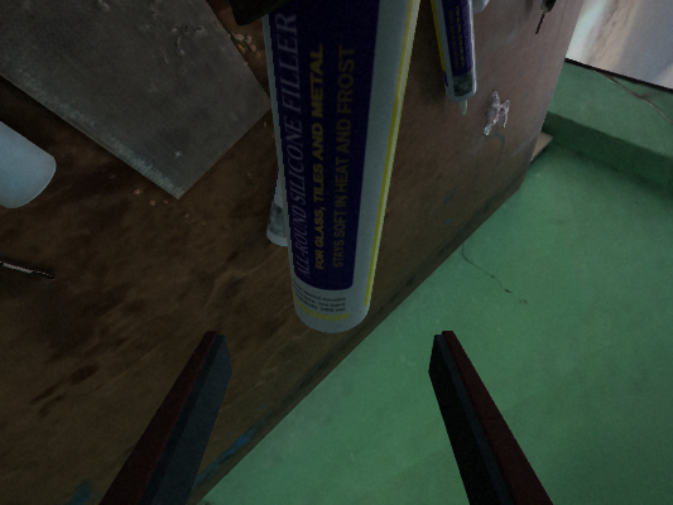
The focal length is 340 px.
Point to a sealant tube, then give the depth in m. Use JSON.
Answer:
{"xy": [450, 43], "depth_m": 0.459}

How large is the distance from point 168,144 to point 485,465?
0.34 meters

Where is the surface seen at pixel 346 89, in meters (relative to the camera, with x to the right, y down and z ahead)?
(0.003, -0.047, 0.099)

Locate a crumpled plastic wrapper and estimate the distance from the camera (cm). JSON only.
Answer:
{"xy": [495, 110], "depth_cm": 67.7}

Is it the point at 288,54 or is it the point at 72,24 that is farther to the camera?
the point at 72,24

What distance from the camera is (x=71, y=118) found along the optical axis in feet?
0.85

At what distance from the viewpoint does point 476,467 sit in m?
0.09

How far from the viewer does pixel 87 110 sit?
0.26 meters

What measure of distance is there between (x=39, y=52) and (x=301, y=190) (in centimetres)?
23.7

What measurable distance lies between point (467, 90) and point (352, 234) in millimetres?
499

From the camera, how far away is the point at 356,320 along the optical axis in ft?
0.65

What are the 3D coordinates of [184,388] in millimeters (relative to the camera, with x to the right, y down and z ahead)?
(-46, 41, 103)

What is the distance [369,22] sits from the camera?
8.8 cm

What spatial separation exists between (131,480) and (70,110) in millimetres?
283

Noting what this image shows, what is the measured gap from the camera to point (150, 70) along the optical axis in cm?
27.6

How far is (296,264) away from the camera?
16.8 centimetres

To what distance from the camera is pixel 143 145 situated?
0.999 ft

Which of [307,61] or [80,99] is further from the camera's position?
[80,99]
